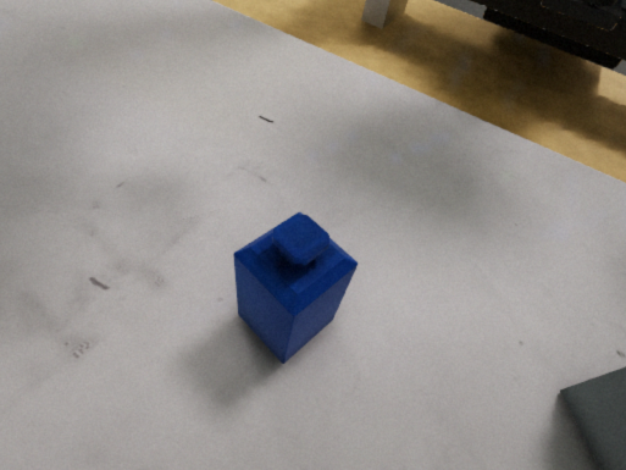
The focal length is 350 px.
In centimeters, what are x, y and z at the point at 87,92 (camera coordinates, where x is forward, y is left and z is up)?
(34.4, 21.3, 13.4)

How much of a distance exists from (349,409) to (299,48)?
1.389ft

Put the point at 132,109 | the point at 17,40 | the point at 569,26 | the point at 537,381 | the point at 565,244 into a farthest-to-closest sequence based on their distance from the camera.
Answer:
the point at 569,26, the point at 17,40, the point at 132,109, the point at 565,244, the point at 537,381

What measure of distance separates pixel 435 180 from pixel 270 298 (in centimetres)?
23.5

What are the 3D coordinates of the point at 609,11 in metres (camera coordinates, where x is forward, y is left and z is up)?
(0.386, -0.315, 0.236)

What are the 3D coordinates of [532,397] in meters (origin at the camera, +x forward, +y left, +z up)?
(0.221, -0.143, -0.106)

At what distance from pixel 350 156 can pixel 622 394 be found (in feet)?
0.860

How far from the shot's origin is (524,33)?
0.587 meters

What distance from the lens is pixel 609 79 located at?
0.604m

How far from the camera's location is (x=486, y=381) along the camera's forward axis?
0.223m

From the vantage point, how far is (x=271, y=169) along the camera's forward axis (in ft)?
1.038

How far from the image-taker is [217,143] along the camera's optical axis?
0.327 m

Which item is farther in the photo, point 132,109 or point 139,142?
point 132,109

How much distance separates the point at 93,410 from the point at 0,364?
59 millimetres

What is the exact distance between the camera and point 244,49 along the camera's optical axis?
1.428ft

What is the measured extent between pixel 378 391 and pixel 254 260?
11.5 centimetres

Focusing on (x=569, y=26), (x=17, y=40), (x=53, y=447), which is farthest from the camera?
(x=569, y=26)

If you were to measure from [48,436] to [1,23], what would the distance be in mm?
438

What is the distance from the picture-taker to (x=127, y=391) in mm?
191

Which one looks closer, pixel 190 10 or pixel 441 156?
pixel 441 156

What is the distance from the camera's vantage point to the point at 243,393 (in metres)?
0.198

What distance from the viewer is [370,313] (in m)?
0.242

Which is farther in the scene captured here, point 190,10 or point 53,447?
point 190,10
